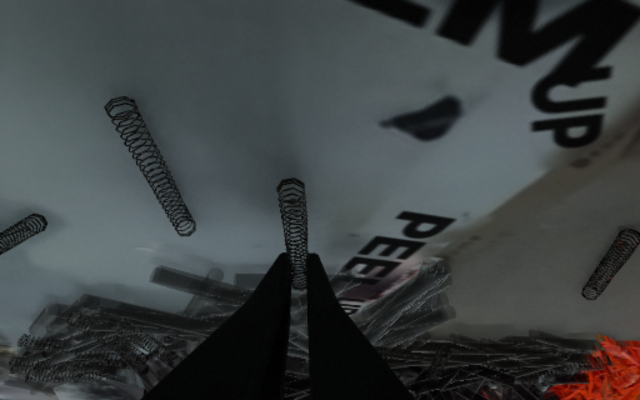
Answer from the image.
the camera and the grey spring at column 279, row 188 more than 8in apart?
nope
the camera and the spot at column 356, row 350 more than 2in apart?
yep
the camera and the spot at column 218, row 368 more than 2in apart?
yep
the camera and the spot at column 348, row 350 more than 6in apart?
nope
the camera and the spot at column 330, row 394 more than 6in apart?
nope
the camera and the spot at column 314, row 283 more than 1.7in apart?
yep
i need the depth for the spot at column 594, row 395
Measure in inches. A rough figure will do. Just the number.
13
